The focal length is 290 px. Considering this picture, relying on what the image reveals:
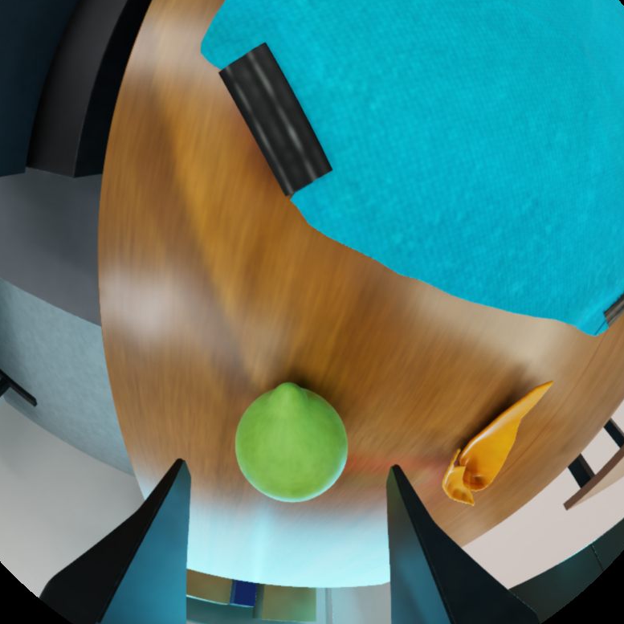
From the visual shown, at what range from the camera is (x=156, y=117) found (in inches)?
2.96

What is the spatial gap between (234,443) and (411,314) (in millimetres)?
121

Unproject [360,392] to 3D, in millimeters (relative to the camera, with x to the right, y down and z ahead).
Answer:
(23, 38, 132)

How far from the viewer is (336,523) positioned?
214mm

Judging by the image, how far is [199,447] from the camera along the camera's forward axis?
6.15 inches

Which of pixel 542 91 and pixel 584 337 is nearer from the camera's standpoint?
pixel 542 91

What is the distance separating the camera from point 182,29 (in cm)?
5.9

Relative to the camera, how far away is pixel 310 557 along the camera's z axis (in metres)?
0.283

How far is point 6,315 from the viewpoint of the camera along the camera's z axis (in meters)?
0.995

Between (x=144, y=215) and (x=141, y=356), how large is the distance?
0.069 m

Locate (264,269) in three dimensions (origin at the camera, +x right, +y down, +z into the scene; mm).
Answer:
(-17, -15, 103)

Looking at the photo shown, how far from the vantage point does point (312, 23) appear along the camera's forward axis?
0.060 metres

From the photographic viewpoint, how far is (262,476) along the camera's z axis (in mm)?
93

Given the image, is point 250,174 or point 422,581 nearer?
point 422,581

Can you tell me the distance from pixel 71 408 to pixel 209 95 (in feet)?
6.642

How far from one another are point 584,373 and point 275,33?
26.7cm

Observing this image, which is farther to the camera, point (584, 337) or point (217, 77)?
point (584, 337)

